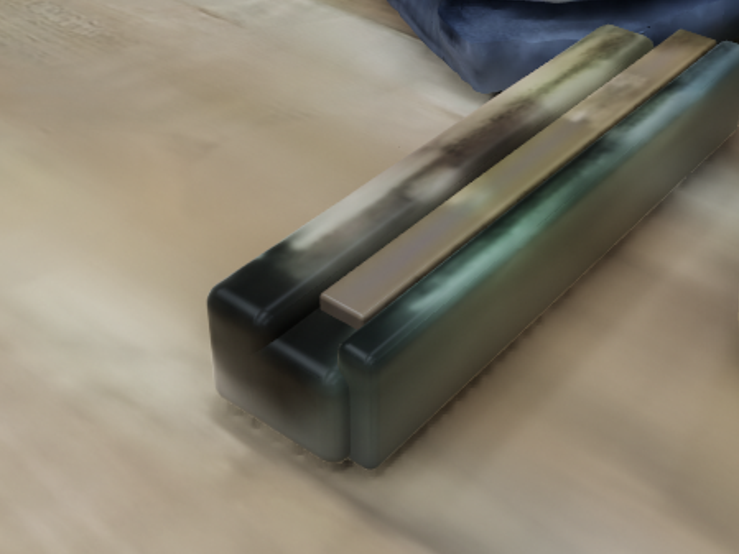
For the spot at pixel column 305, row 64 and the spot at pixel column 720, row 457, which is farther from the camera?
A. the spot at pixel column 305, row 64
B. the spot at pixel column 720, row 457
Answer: A
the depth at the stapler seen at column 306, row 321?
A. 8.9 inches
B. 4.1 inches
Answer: A
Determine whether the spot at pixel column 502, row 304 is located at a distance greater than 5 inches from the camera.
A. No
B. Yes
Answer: B
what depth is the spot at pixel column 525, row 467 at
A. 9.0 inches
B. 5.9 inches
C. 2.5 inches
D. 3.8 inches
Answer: A
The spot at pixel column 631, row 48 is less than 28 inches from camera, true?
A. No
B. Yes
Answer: B
